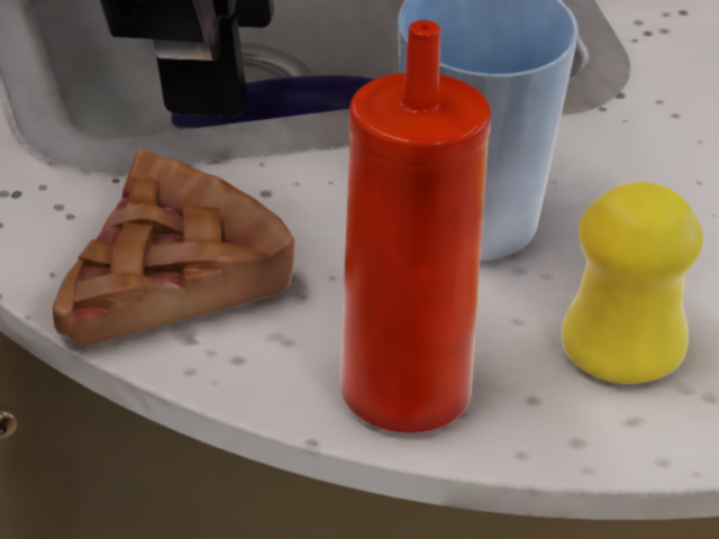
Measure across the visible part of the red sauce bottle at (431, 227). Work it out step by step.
Physical span ≈ 3.4 cm
Endpoints: (346, 224), (481, 229)
Apparent span = sqrt((481 - 346)^2 + (229 - 224)^2) = 135 px
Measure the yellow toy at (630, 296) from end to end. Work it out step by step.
Physical span ≈ 5.4 cm
Endpoints: (618, 382), (648, 181)
Apparent span = sqrt((648 - 618)^2 + (382 - 181)^2) = 203 px
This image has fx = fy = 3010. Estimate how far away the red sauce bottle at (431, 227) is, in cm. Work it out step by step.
Distance = focal length * physical span / apparent span = 3010 * 3.4 / 135 = 75.8 cm
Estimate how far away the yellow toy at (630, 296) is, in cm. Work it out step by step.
Distance = focal length * physical span / apparent span = 3010 * 5.4 / 203 = 80.1 cm
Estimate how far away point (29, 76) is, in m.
0.884
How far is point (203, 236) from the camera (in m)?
0.805
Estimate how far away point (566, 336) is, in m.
0.798
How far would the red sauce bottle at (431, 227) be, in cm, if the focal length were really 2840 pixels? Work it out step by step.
Distance = focal length * physical span / apparent span = 2840 * 3.4 / 135 = 71.5 cm
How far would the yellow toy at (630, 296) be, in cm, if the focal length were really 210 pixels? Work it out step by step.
Distance = focal length * physical span / apparent span = 210 * 5.4 / 203 = 5.6 cm
